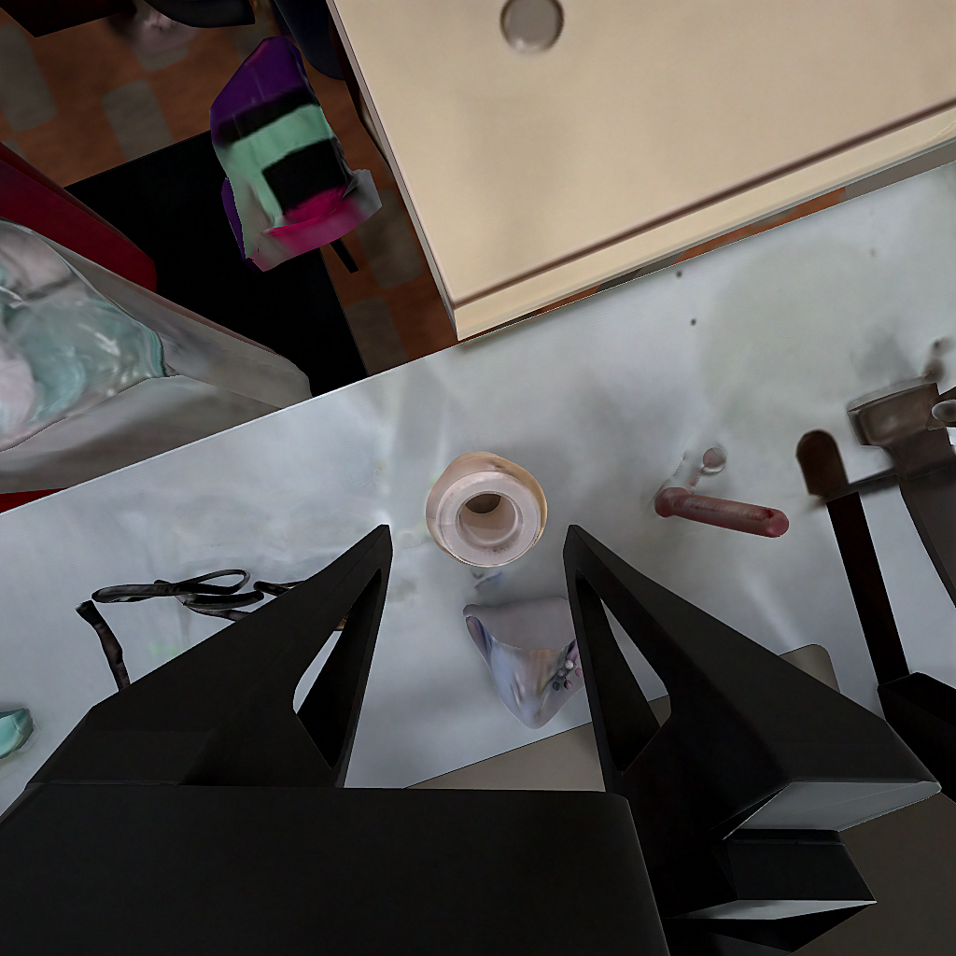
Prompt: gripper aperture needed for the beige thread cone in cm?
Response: 3.5 cm.

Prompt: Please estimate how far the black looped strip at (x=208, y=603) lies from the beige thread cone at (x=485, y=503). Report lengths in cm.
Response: 14.6 cm.

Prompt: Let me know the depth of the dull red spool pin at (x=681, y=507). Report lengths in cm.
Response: 18.7 cm.

